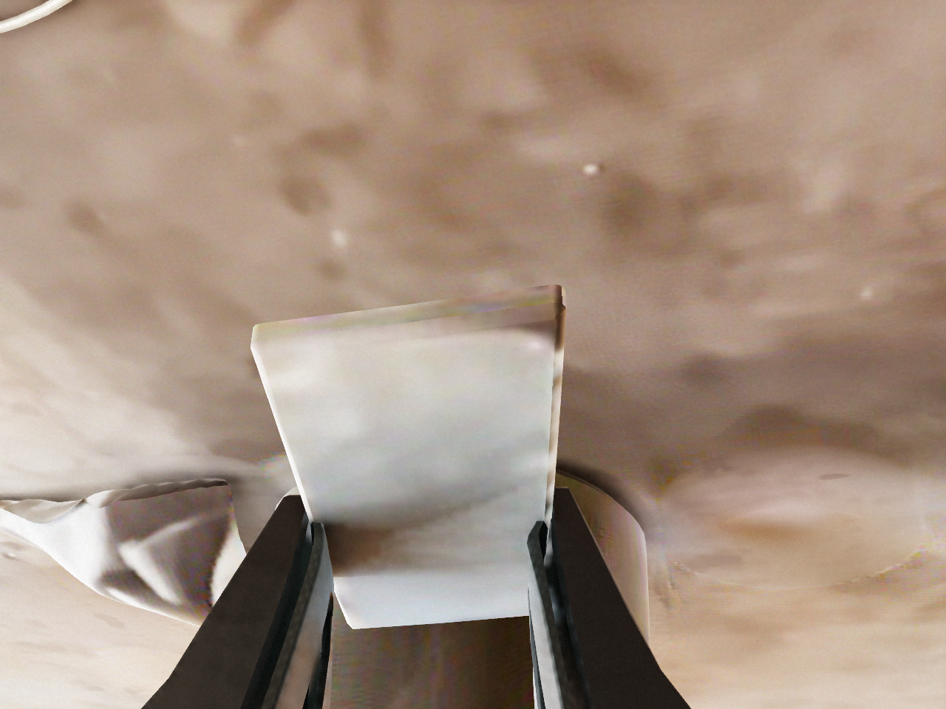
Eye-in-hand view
Sideways move to line up with the grey rag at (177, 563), please. [cm] A rough figure will do. Just about 8 centimeters left.
how far is the thin curved wire off the gripper centerline, left or right? [cm] A rough figure will do. Just about 6 centimeters left.
how far do the fingers have to go forward to get to the thin curved wire
[cm] A rough figure will do. I'd say 7 centimeters.
What's the forward offset of the grey rag from the fingertips along the tool axis? [cm] A rough figure will do. Something like 9 centimeters.
